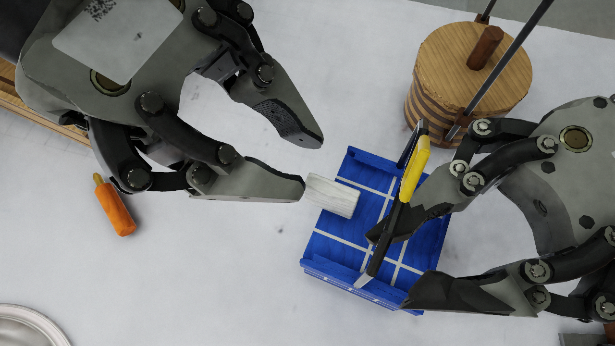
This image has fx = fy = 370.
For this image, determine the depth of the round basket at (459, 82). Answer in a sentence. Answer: In camera coordinates, the round basket at (459, 82) has a depth of 25.5 cm.
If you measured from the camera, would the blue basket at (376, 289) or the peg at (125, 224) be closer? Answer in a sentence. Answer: Of the two, the blue basket at (376, 289) and the peg at (125, 224), the one nearest the camera is the blue basket.
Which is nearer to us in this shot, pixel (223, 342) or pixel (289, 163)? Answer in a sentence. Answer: In this photo, of pixel (223, 342) and pixel (289, 163), the one closer to the camera is pixel (223, 342).
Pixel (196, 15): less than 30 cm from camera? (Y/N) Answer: Y
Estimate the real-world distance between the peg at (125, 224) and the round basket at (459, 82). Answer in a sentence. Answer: The vector from the peg at (125, 224) to the round basket at (459, 82) has a length of 26.0 cm.
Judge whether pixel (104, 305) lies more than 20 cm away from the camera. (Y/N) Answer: Y
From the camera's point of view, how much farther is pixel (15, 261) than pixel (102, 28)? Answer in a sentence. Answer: Relative to pixel (102, 28), pixel (15, 261) is further back by 14.6 cm.
